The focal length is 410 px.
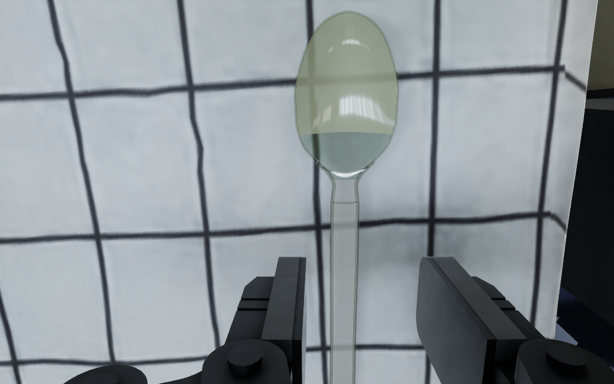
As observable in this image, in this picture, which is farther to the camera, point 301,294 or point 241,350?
point 301,294

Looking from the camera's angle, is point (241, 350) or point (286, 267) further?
point (286, 267)

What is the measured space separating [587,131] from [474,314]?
11.39 inches

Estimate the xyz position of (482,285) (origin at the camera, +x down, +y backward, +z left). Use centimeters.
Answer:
(2.1, -9.3, -4.0)

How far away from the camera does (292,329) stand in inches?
2.73

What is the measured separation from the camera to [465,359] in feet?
0.247

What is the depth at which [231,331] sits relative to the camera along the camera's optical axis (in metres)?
0.076

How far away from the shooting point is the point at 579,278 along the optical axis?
0.310 m

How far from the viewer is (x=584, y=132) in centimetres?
30.0

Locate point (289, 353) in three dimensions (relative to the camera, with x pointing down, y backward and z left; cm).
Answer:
(2.6, -6.7, 0.3)

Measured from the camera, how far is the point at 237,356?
58 millimetres

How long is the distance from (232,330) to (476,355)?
1.70 inches

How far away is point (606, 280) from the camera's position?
11.09 inches

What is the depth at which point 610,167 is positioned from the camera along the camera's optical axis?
27.6 centimetres

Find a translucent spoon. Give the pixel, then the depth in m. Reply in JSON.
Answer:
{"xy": [334, 107], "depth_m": 0.127}

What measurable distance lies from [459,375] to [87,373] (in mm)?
63

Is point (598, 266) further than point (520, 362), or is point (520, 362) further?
point (598, 266)
